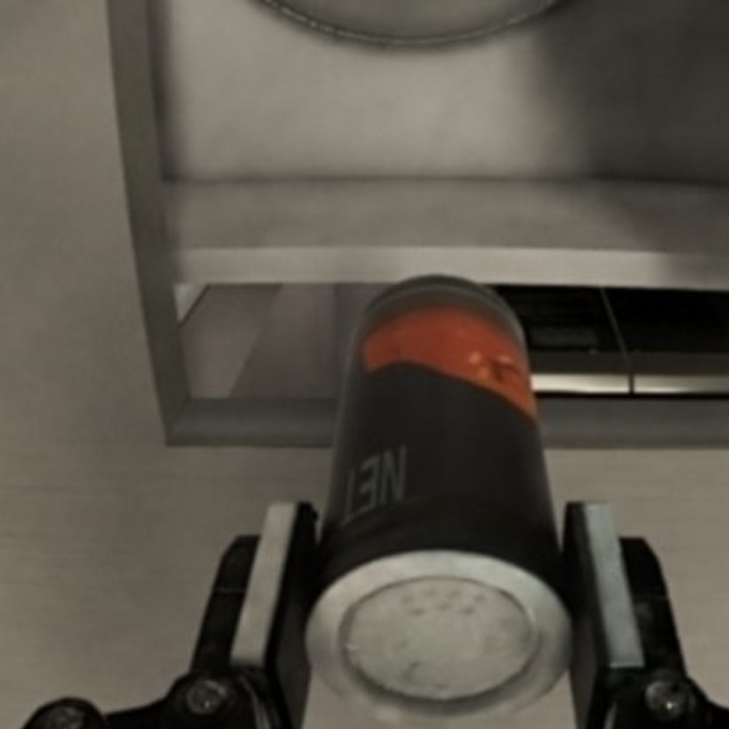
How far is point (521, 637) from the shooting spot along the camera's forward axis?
0.411 feet

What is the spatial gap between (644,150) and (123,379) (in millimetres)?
301

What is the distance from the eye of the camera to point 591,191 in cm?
44.4

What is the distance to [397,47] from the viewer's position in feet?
1.459

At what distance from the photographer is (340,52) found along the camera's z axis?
0.449 m

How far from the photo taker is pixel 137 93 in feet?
0.985

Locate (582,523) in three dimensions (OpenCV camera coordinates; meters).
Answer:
(0.033, 0.024, 0.129)

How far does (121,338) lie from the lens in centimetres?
32.0

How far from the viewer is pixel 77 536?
0.367m

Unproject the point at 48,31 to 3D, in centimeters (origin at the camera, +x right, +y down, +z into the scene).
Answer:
(-10.7, -11.2, 27.0)

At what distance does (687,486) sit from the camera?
12.78 inches

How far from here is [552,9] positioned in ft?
1.398

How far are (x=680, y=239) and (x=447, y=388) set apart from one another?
264mm

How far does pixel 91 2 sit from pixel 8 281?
10.9 centimetres

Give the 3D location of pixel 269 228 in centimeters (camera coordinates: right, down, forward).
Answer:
(-4.4, -6.3, 40.1)
